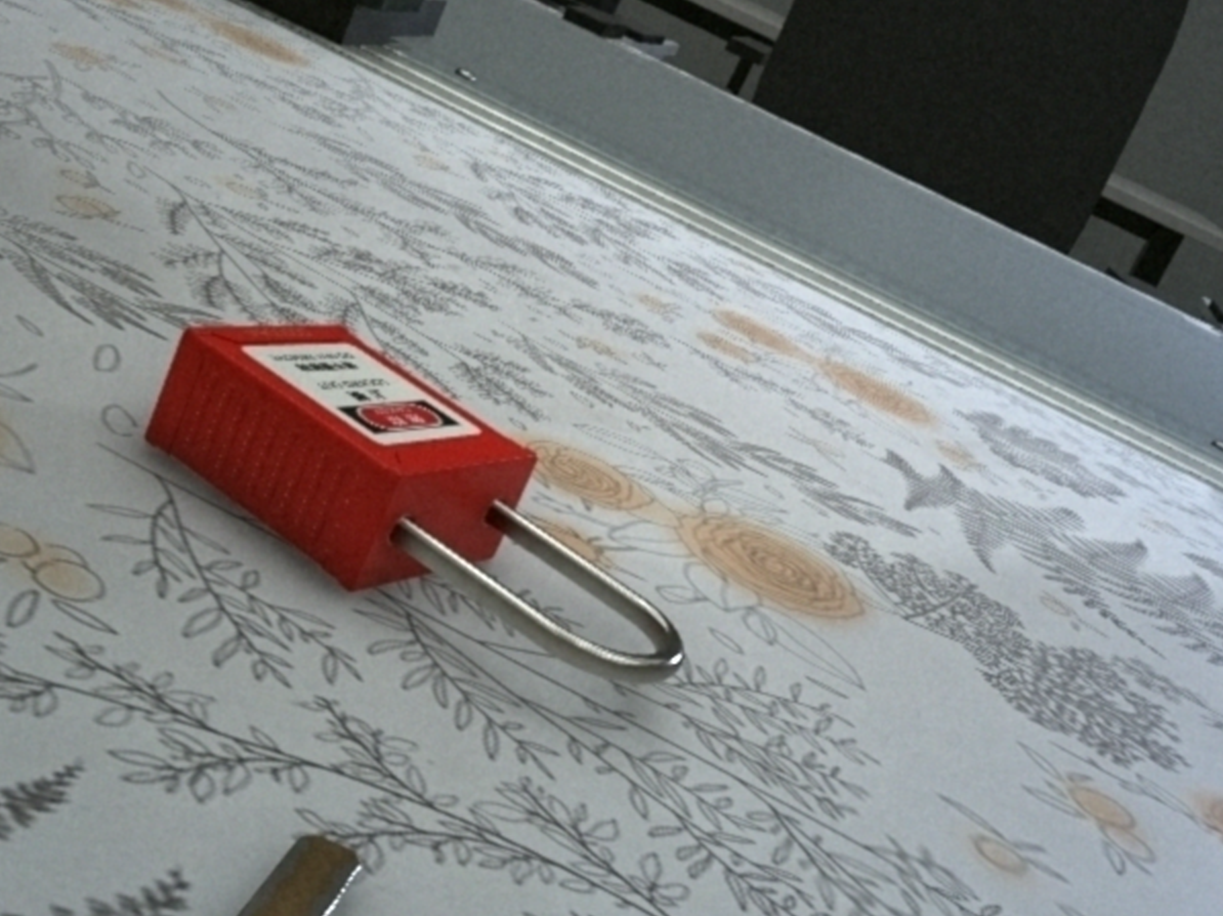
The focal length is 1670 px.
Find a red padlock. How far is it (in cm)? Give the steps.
Position in the image: (334, 410)
Endpoints: (176, 348), (673, 674)
Size in pixels = sqrt((673 - 176)^2 + (674 - 348)^2) = 594 px
Real size: about 9.0 cm
Distance from the camera = focal length * real size / size in pixels = 1670 * 9.0 / 594 = 25.3 cm
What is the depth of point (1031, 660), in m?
0.346
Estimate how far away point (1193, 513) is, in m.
0.556
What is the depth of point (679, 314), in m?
0.498
